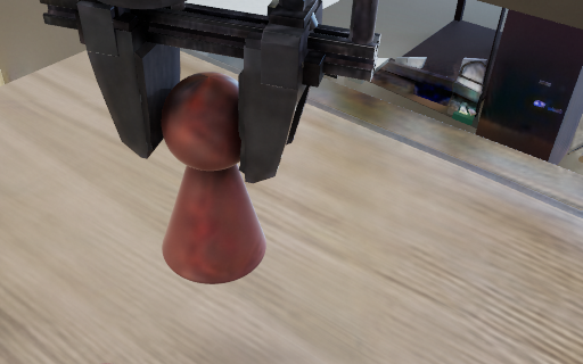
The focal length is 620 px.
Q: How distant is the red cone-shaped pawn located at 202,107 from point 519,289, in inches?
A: 8.4
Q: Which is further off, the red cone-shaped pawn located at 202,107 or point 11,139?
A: point 11,139
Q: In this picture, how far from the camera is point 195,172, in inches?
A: 8.1
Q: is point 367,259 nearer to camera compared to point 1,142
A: Yes
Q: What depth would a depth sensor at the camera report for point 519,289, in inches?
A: 12.6
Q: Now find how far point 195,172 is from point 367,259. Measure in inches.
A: 6.0
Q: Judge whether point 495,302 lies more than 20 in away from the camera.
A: No
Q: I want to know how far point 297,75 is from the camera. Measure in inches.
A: 6.5
